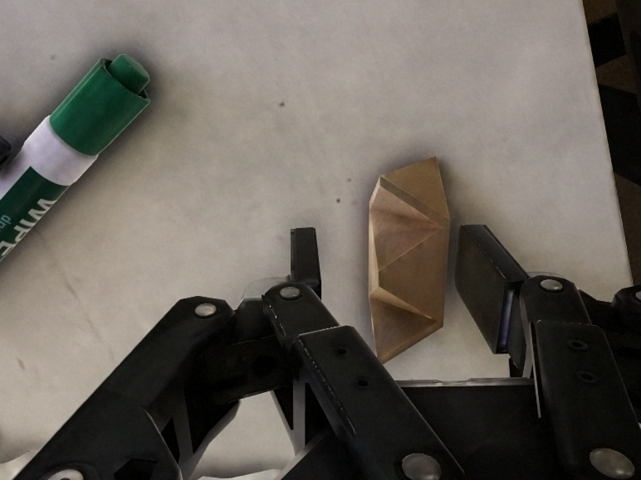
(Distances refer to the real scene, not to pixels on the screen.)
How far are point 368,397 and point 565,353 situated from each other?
0.036 m

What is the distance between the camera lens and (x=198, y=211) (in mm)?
181

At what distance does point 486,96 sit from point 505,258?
0.055 metres

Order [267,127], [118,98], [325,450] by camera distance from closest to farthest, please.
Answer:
[325,450], [118,98], [267,127]

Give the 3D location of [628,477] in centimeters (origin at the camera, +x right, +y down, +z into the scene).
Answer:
(3.9, 3.0, 7.2)

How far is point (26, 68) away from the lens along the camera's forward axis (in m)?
0.161

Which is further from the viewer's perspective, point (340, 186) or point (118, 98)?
point (340, 186)

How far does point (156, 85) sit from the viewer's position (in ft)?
0.543

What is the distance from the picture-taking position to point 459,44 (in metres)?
0.166

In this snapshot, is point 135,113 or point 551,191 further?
point 551,191

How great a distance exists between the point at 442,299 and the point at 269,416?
85 mm

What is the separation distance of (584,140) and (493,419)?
120mm

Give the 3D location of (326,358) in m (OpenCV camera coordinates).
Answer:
(0.001, 0.020, 0.095)

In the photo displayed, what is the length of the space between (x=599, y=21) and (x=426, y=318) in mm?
1141

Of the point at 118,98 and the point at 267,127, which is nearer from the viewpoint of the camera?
the point at 118,98

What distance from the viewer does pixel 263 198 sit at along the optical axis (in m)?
0.181

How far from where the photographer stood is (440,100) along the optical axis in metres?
0.172

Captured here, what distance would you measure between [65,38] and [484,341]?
6.70 inches

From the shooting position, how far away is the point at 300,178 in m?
0.179

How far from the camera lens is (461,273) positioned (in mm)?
169

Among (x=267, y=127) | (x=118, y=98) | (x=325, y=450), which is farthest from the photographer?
(x=267, y=127)

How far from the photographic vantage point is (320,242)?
0.188m

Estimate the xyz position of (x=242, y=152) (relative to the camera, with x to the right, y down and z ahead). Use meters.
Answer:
(-0.025, -0.028, 0.175)
